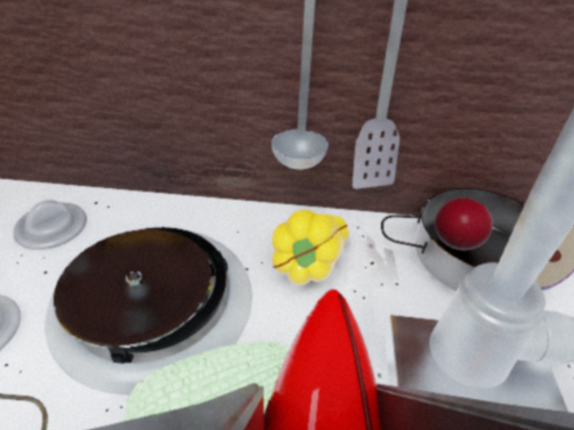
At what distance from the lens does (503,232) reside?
342 millimetres

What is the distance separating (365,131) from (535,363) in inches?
6.65

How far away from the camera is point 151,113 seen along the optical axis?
0.320m

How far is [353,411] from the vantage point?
7.0 cm

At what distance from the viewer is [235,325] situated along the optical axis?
26.1 centimetres

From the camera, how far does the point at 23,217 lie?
33.0cm

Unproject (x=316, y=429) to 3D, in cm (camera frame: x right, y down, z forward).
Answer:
(0.4, 3.3, 6.8)

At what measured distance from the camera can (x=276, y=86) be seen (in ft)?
0.978

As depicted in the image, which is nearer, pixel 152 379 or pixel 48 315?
pixel 152 379

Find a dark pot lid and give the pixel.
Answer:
[143, 309]

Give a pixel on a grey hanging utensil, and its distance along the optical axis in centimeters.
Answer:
(298, 142), 31.9 centimeters

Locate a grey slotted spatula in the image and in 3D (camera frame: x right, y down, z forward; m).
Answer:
(382, 103), at (0.061, -0.073, 0.286)

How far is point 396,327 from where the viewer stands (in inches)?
10.00

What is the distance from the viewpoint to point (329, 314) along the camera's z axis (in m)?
0.079

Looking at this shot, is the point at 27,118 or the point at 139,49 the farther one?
the point at 27,118

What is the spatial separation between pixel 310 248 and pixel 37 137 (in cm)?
24.2

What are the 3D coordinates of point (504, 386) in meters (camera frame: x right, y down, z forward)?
(0.111, 0.088, 0.230)

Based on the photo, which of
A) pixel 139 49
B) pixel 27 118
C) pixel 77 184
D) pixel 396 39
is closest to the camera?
pixel 396 39

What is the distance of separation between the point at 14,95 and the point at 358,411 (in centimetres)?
35.3

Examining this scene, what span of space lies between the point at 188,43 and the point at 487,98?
0.199 m
